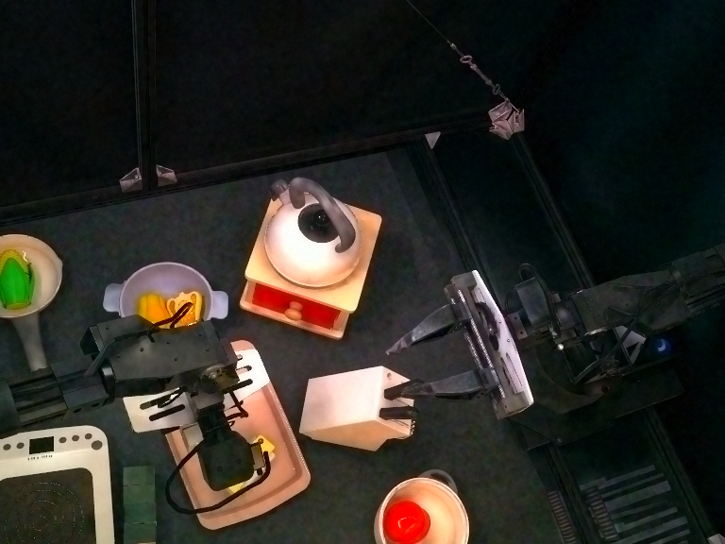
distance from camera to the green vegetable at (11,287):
102.5 cm
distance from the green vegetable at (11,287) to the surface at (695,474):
99.8 cm
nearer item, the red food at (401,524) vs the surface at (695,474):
the red food at (401,524)
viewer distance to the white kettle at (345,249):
98.5 cm
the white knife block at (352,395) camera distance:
100.3 cm
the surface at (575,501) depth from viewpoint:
109.2 cm
